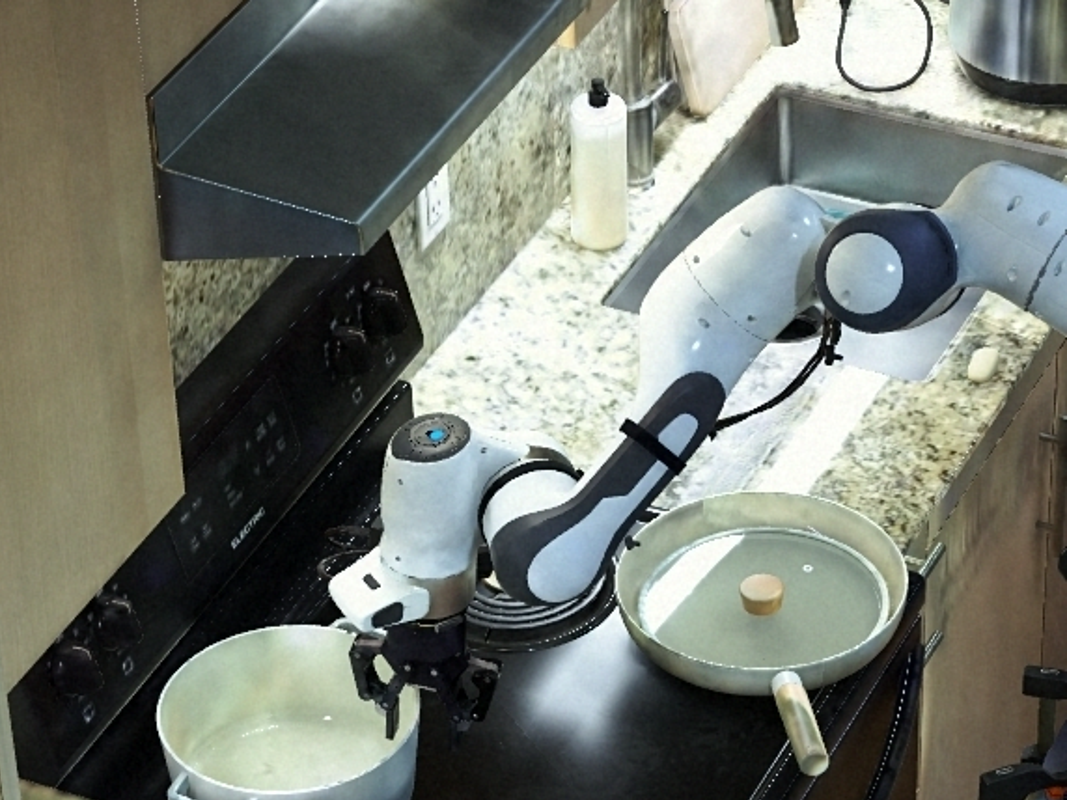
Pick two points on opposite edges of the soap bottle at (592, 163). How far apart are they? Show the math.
Actual span ≈ 6.3 cm
Edge pixels: (571, 164), (626, 163)
Span in the image = √((626 - 571)² + (164 - 163)²) = 55 px
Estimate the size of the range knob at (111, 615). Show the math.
Actual span ≈ 5.3 cm
Edge pixels: (105, 595), (123, 648)
Span in the image = √((123 - 105)² + (648 - 595)²) = 56 px
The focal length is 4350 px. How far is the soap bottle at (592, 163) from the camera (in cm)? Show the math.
Depth = focal length × actual span / span in the image = 4350 × 6.3 / 55 = 498.3 cm
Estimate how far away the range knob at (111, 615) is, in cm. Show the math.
Depth = focal length × actual span / span in the image = 4350 × 5.3 / 56 = 411.7 cm
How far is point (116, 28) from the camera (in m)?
3.336
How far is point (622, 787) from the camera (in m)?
4.129
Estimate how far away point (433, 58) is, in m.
3.647
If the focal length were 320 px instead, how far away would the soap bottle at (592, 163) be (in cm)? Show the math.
Depth = focal length × actual span / span in the image = 320 × 6.3 / 55 = 36.7 cm
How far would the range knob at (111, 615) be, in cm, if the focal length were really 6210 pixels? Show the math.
Depth = focal length × actual span / span in the image = 6210 × 5.3 / 56 = 587.7 cm
